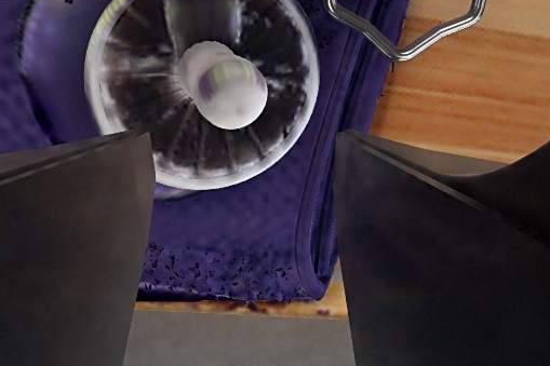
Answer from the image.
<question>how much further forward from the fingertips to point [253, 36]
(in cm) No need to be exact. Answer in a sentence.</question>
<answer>The forward offset of point [253, 36] from the gripper's fingertips along the approach axis is 4 cm.</answer>
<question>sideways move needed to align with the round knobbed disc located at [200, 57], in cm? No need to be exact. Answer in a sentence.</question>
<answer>Centering the tool tip on the round knobbed disc located at [200, 57] calls for a sideways translation of 1 cm to the left.</answer>
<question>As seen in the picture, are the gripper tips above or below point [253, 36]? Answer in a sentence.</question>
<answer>The gripper tips appear below point [253, 36] in the picture.</answer>
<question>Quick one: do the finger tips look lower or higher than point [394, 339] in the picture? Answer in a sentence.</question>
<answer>The finger tips are higher in the picture.</answer>
